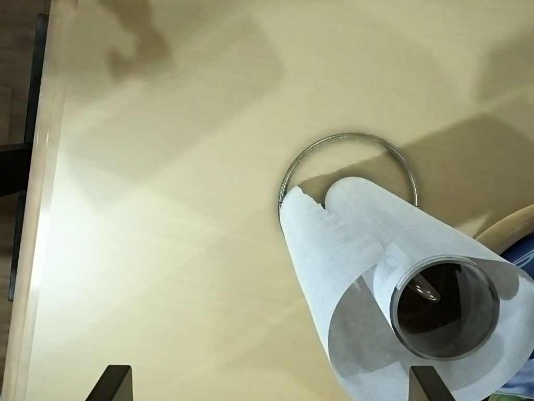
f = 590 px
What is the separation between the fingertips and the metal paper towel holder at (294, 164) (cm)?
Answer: 33.6cm
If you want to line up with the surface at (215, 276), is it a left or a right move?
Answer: left
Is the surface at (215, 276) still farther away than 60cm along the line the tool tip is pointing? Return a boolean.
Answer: false
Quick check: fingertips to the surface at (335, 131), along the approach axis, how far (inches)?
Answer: 13.2in
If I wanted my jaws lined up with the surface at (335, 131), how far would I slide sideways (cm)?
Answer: 5.9cm right
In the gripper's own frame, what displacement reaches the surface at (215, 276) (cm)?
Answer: 4.8cm left, 5.5cm down and 33.8cm forward
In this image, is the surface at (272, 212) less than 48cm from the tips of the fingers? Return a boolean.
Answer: true
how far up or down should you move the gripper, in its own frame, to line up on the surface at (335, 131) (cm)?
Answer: 7.6cm up
